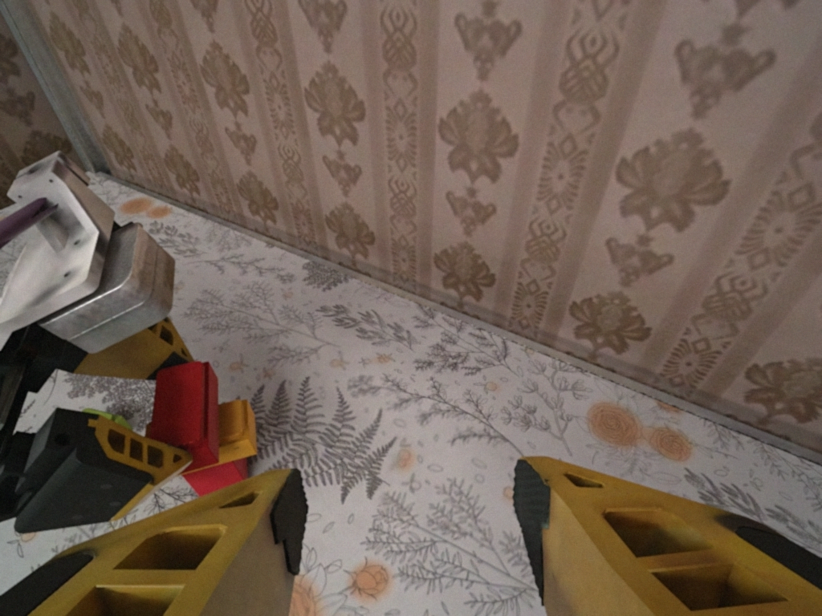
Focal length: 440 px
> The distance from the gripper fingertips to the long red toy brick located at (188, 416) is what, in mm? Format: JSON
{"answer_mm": 207}
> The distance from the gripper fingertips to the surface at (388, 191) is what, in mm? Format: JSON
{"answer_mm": 376}
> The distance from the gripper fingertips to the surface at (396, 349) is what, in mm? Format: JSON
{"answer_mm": 313}
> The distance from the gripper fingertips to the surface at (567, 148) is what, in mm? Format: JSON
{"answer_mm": 298}
